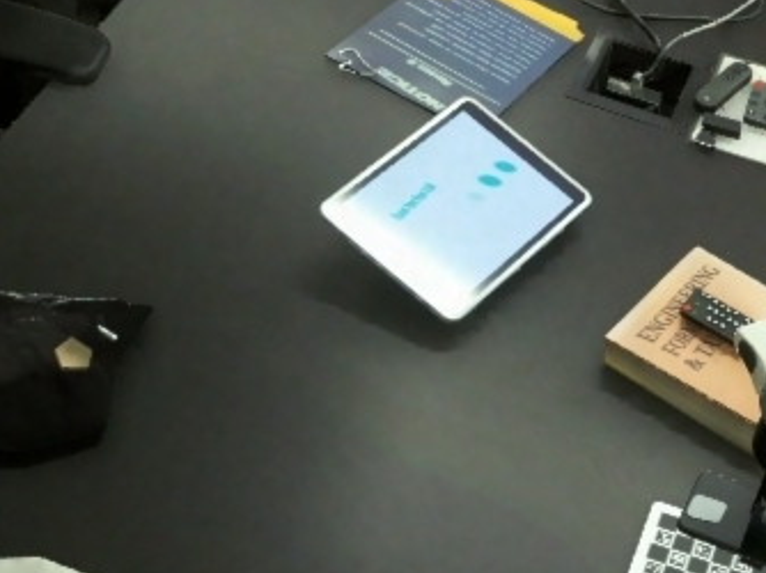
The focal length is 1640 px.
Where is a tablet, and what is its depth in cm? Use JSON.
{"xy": [439, 209], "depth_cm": 176.2}
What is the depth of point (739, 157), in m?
1.99
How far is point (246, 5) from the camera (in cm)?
203.0
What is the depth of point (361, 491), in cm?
157.0
